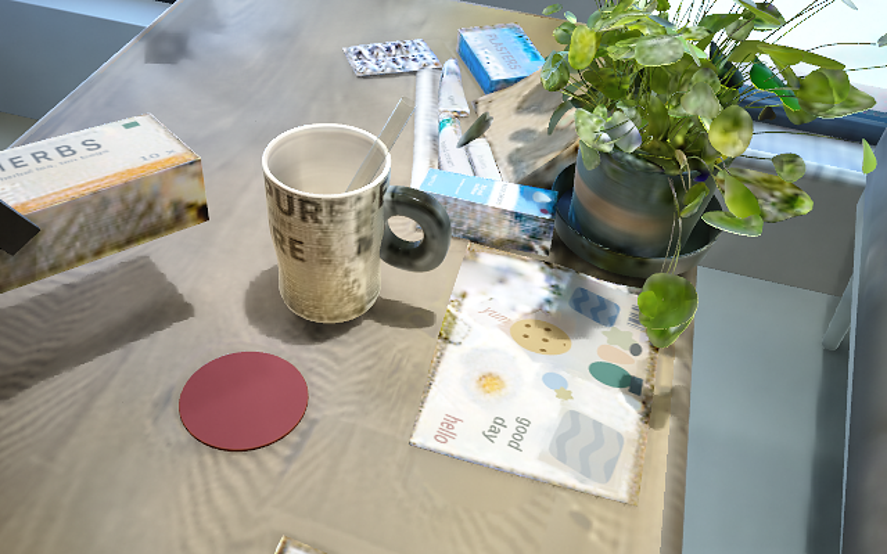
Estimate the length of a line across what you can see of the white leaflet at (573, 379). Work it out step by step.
Actual size ≈ 16.6 cm
Edges: (436, 342), (652, 401)
Size in pixels = √((652 - 436)² + (401 - 342)²) = 224 px
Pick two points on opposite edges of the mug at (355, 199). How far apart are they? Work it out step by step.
Actual size ≈ 13.9 cm
Edges: (343, 124), (372, 303)
Size in pixels = √((372 - 343)² + (303 - 124)²) = 181 px
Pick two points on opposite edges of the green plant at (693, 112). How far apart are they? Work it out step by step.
Actual size ≈ 20.9 cm
Edges: (600, 4), (785, 219)
Size in pixels = √((785 - 600)² + (219 - 4)²) = 284 px
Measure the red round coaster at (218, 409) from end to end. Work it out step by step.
Actual size ≈ 8.8 cm
Edges: (179, 401), (307, 401)
Size in pixels = 307 - 179 = 128 px
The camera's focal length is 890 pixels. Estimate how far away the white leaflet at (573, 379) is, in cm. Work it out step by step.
Distance = focal length × actual size / size in pixels = 890 × 16.6 / 224 = 66.0 cm
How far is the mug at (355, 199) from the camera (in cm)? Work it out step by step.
Distance = focal length × actual size / size in pixels = 890 × 13.9 / 181 = 68.3 cm
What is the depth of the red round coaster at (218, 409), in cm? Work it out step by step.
Distance = focal length × actual size / size in pixels = 890 × 8.8 / 128 = 61.2 cm
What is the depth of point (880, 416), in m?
0.984
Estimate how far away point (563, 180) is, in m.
0.819
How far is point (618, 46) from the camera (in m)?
0.597
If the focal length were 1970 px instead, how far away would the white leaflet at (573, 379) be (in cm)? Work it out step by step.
Distance = focal length × actual size / size in pixels = 1970 × 16.6 / 224 = 146.0 cm
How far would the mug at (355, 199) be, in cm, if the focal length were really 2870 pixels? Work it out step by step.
Distance = focal length × actual size / size in pixels = 2870 × 13.9 / 181 = 220.4 cm
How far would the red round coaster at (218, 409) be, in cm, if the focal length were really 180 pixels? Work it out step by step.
Distance = focal length × actual size / size in pixels = 180 × 8.8 / 128 = 12.4 cm
